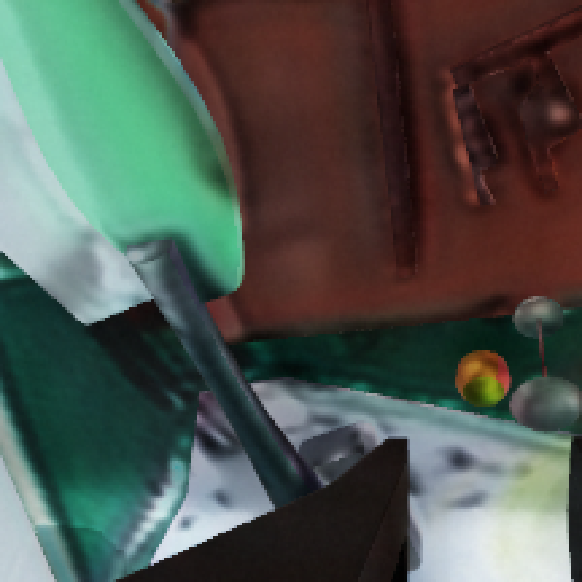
The camera's distance to the surface at (x=346, y=445) is greater than its distance to the dark branched component at (x=551, y=111) by 4 cm.
Of the surface at (x=580, y=20) and the surface at (x=397, y=405), the one nearer the lens is the surface at (x=580, y=20).
From where the picture was taken, the surface at (x=265, y=206) is about 17 cm away.
